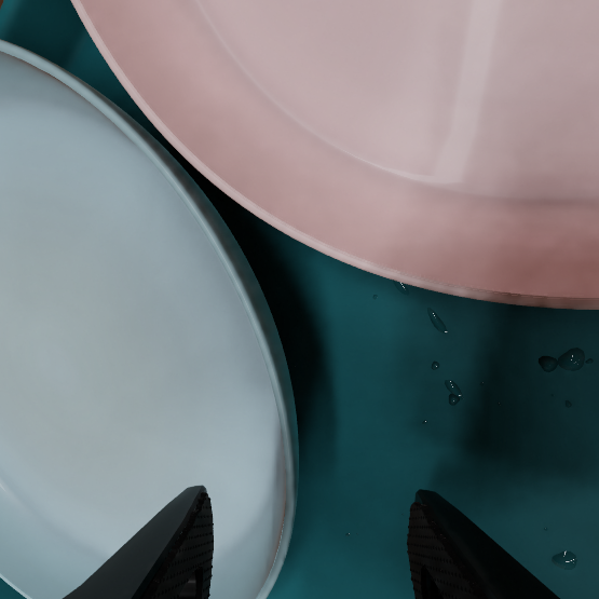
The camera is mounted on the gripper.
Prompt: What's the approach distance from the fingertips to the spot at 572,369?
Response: Approx. 11 millimetres.

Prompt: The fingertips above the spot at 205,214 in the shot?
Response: No.

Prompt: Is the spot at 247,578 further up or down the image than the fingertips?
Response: Down.

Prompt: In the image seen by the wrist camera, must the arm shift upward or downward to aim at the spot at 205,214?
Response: Up.

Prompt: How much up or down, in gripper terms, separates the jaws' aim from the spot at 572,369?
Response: Up by 28 millimetres.

